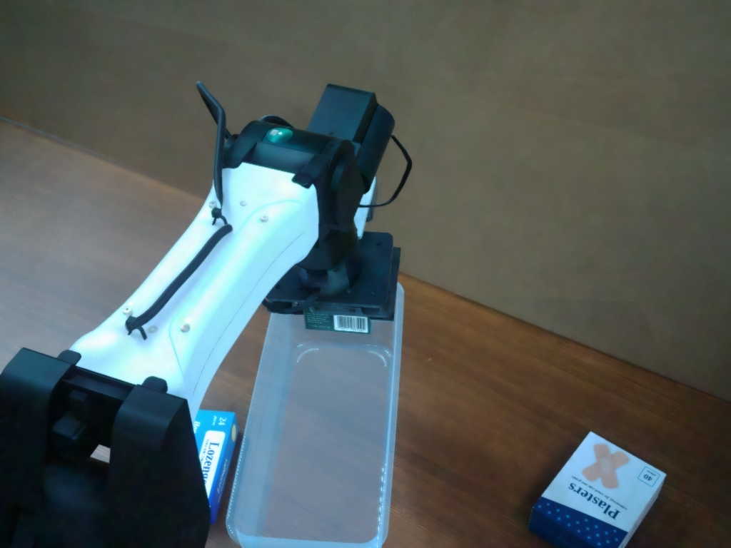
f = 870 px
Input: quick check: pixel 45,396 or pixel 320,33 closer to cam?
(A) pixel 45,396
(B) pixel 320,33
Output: (A) pixel 45,396
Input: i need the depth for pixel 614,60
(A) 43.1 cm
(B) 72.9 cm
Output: (B) 72.9 cm
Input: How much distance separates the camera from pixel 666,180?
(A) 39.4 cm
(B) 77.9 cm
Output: (B) 77.9 cm
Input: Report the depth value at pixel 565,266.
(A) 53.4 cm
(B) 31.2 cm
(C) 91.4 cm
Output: (C) 91.4 cm
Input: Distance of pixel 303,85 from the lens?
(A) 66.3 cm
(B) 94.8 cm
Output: (B) 94.8 cm
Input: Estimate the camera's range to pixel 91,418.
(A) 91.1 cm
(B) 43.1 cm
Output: (B) 43.1 cm
